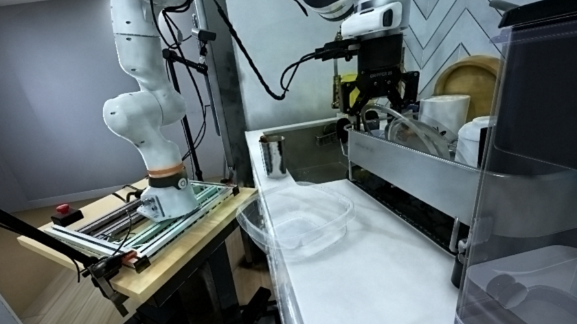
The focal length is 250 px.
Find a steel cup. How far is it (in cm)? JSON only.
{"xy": [277, 146], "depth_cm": 59.8}
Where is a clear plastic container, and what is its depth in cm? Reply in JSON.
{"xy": [303, 208], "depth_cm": 47.8}
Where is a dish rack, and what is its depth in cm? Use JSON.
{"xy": [430, 196], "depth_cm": 30.7}
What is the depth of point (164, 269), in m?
0.67
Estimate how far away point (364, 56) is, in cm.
44.0
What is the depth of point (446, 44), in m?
0.75
